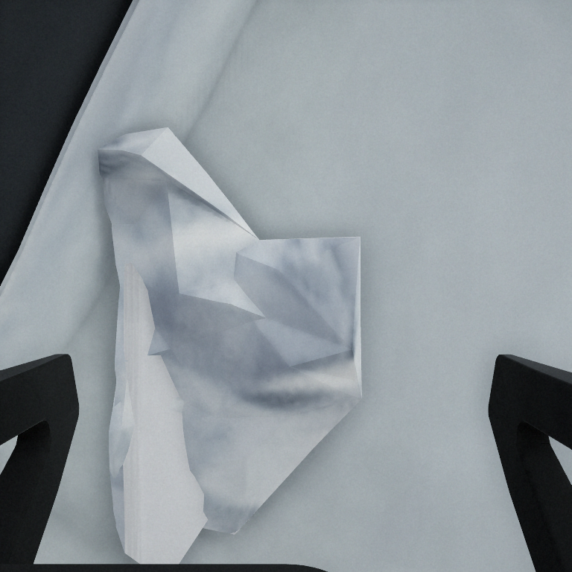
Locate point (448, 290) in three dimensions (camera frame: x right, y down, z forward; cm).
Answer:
(3.9, 0.1, 14.4)

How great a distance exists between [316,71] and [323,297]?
0.055 metres

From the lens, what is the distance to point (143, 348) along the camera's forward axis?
0.140 meters

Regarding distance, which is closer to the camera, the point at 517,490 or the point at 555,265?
the point at 517,490

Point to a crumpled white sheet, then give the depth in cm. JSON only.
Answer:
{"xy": [213, 321], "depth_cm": 12.9}

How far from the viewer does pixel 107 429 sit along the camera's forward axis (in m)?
0.158

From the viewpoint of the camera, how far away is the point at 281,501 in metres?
0.157

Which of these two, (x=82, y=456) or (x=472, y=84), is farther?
(x=82, y=456)

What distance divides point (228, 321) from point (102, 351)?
1.79 inches

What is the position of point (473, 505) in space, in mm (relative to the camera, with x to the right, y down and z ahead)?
(47, 55, 151)

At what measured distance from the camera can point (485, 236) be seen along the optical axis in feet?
0.464

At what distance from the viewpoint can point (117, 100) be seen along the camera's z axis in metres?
0.122

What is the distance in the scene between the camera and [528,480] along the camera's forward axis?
0.343ft

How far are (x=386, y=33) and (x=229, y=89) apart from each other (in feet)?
0.125

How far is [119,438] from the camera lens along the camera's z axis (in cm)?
14.4

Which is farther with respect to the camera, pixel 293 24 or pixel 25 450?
pixel 293 24

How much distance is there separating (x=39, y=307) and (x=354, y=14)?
99 mm

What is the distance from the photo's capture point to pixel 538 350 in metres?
0.144
